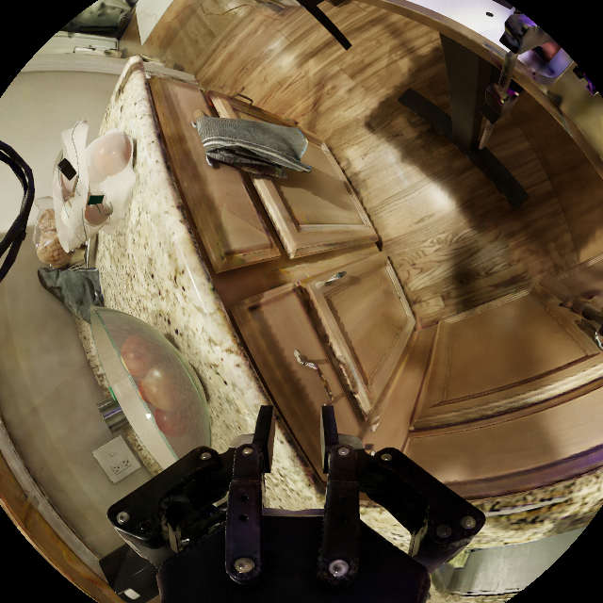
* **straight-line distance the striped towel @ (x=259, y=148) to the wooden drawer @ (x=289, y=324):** 31 cm.
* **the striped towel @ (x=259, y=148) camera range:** 39 cm.
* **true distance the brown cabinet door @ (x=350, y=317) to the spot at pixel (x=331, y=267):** 13 cm.
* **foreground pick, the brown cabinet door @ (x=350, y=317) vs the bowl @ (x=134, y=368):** The bowl.
